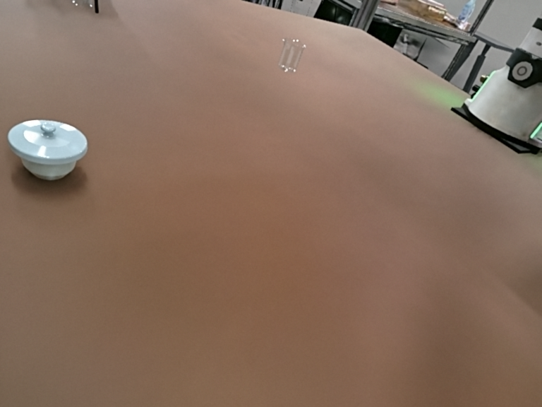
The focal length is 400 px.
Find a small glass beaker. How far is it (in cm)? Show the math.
Position in the image: (298, 47)
Opposite edges: (282, 70), (296, 39)
Apparent size = sqrt((296 - 282)^2 + (70 - 39)^2) = 34 px
Actual size ≈ 6.0 cm
Distance = focal length * actual size / apparent size = 400 * 6.0 / 34 = 70.6 cm
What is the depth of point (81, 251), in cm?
25.5
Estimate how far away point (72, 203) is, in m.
0.29
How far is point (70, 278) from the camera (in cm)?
23.8
